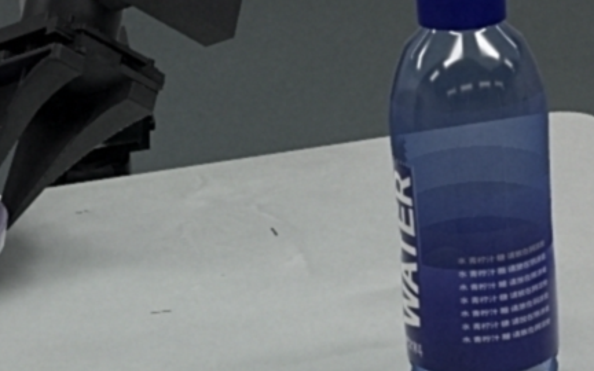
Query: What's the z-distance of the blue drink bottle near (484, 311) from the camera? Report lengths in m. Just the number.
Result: 1.2
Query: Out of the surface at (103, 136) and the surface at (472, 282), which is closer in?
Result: surface at (472, 282)
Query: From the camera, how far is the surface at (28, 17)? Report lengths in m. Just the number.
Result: 1.5
